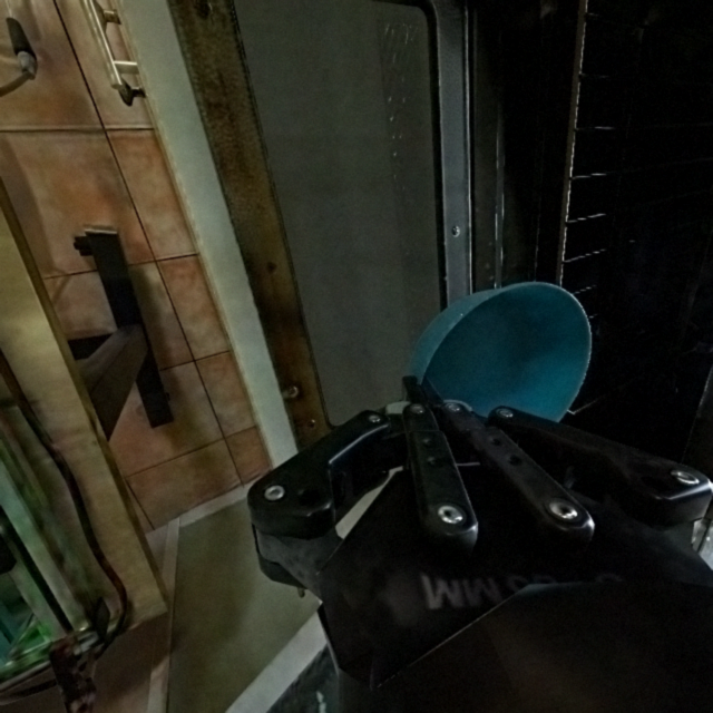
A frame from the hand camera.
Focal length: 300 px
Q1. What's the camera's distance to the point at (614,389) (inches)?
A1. approximately 11.2 in

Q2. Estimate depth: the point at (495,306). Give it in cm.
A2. approximately 19.1 cm

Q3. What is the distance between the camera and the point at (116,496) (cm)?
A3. approximately 40.6 cm

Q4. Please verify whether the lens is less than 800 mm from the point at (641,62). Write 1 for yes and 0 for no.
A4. 1

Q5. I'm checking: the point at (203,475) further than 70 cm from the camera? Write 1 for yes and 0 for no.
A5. 1

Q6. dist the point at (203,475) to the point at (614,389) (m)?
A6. approximately 1.381 m

